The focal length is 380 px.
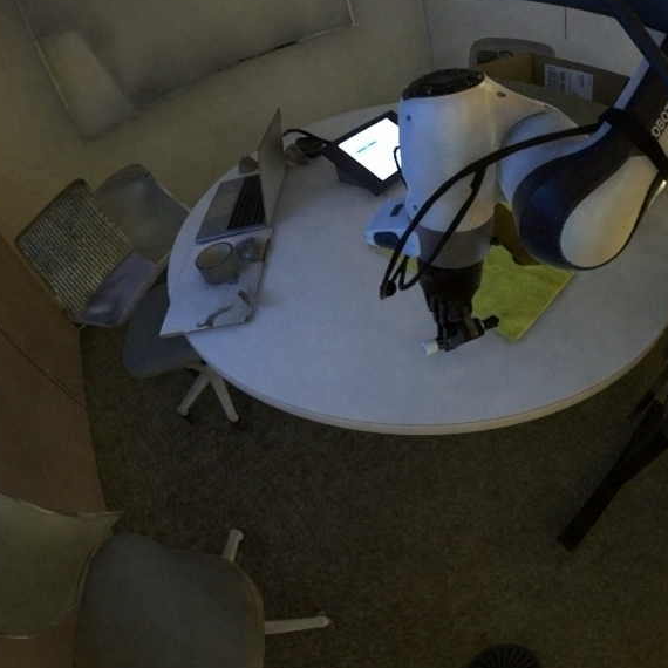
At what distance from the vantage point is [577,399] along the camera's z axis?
0.463 metres

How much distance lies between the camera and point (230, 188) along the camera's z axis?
3.520ft

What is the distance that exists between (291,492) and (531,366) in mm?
940

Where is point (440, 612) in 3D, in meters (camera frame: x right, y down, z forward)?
(0.292, 0.783, 0.847)

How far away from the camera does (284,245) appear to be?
826mm

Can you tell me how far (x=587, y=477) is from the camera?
0.965 m

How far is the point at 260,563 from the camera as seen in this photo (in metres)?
1.050

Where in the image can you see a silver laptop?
(256, 200)

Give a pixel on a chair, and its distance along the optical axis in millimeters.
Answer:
(193,604), 584 millimeters

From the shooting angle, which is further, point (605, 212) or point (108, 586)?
point (108, 586)

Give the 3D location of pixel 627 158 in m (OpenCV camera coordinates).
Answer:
(0.185, -0.108, 0.172)

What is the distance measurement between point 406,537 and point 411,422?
71.9 centimetres

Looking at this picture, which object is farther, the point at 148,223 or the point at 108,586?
the point at 148,223

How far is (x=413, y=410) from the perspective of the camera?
51.0cm

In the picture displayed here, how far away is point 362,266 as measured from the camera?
28.38 inches

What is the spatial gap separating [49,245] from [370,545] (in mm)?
1600

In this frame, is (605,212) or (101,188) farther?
(101,188)

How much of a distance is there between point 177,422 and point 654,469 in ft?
5.893

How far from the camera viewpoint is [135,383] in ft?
5.471
